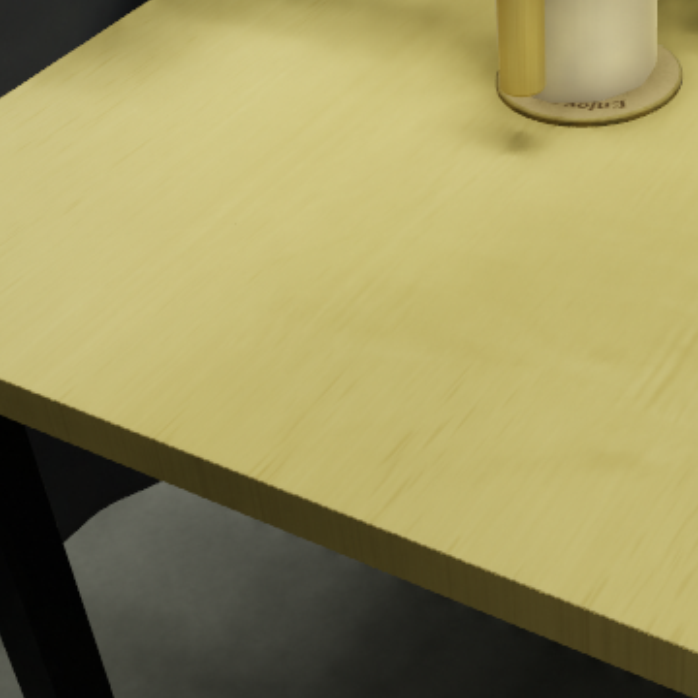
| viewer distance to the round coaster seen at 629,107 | 750 millimeters |
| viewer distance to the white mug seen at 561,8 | 727 millimeters |
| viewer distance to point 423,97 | 792 millimeters |
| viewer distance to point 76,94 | 840 millimeters |
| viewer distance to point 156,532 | 1627 millimeters |
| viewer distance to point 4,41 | 1336 millimeters |
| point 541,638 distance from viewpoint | 1449 millimeters |
